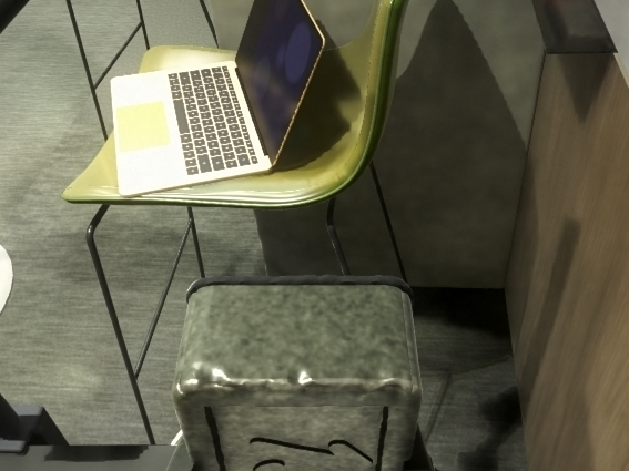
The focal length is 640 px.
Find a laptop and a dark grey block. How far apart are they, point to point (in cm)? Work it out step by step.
Laptop: pixel (267, 72), depth ≈ 97.1 cm
Dark grey block: pixel (326, 430), depth ≈ 13.8 cm
Offset in the image plane ≈ 27.3 cm
Depth offset = 97.1 - 13.8 = 83.3 cm
Total distance = √(offset in the image plane² + depth offset²) = √(27.3² + 83.3²) = 87.7 cm
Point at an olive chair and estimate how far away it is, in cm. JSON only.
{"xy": [347, 136], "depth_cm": 91.7}
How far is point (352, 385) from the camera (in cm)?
12.2
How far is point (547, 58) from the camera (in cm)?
119.0
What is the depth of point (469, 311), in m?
1.63
